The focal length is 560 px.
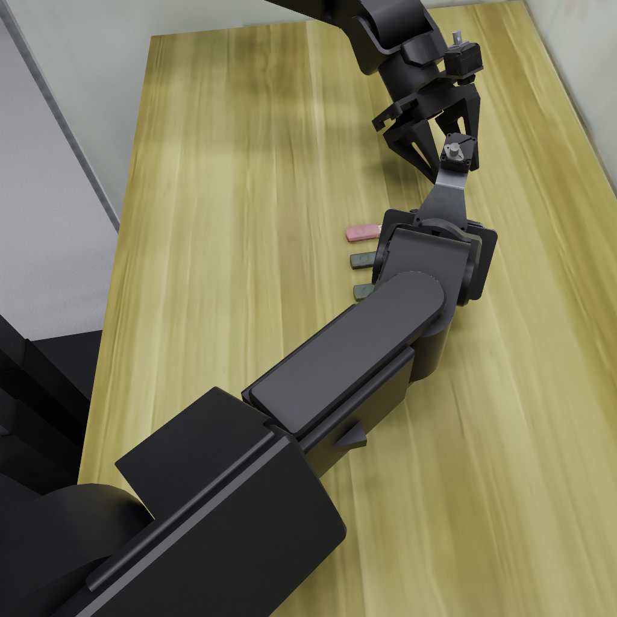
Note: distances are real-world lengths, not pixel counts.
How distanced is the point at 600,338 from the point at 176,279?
0.457 m

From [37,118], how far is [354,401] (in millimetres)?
2064

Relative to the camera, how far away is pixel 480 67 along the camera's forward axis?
52.3 cm

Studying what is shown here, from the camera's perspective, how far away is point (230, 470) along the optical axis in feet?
0.916

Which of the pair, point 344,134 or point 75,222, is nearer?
point 344,134

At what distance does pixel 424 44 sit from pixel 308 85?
277 millimetres

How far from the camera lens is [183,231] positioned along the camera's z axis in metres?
0.685

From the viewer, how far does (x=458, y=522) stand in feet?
1.593

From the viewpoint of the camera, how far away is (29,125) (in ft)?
6.494

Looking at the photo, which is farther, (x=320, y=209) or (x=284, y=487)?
(x=320, y=209)

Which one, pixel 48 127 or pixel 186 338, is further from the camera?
pixel 48 127

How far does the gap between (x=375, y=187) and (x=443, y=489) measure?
37.3 cm

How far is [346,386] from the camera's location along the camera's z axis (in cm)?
33.5

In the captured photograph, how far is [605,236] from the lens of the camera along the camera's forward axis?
0.639m

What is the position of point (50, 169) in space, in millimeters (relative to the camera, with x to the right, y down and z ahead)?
(-848, -458, 1852)

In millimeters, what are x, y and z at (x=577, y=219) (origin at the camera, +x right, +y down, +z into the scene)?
(312, -103, 655)

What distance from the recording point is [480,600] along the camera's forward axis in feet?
1.486

